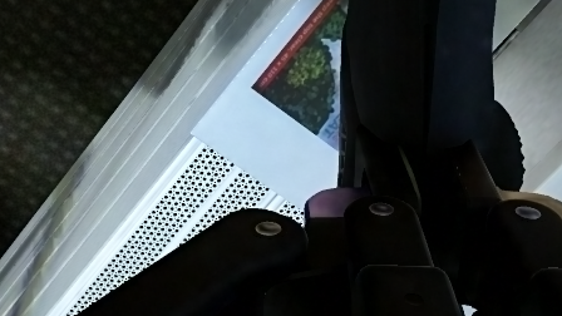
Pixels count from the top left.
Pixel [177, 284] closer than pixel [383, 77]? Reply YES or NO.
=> YES
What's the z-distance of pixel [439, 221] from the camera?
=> About 15.6 centimetres.
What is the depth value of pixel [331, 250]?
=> 12.5 centimetres, roughly.
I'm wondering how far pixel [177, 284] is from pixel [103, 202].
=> ~58.5 centimetres
